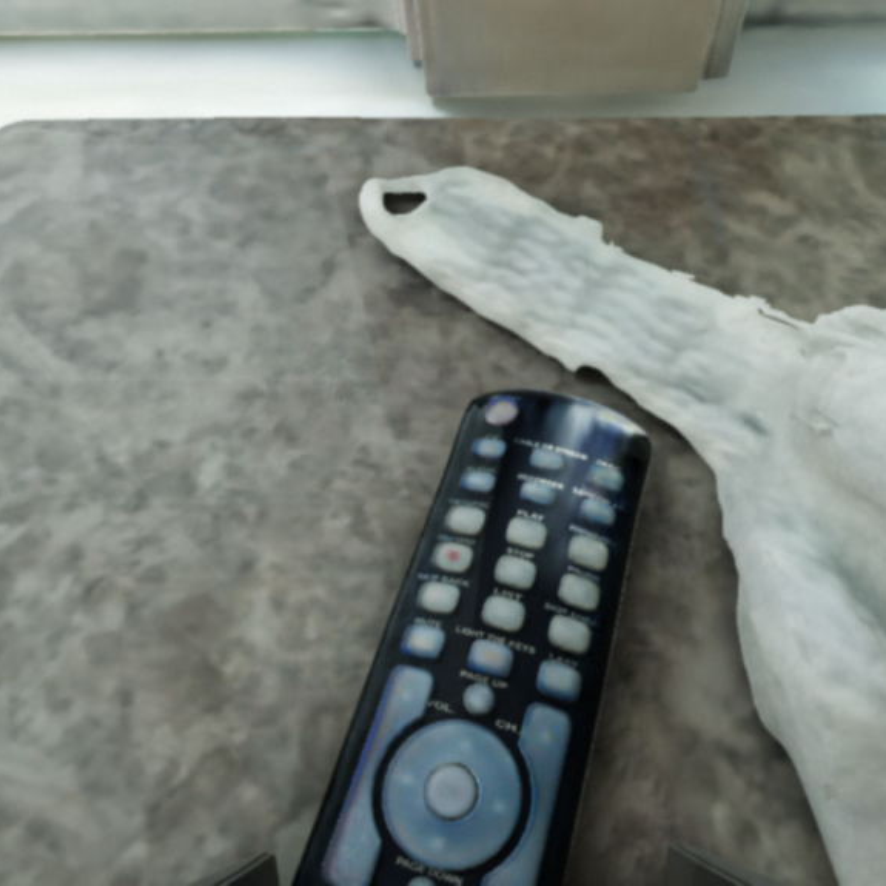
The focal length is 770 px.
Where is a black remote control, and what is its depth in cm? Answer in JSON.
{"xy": [506, 618], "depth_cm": 15.9}
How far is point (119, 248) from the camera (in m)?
0.251
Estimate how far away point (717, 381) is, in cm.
20.7
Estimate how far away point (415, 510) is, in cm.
20.1
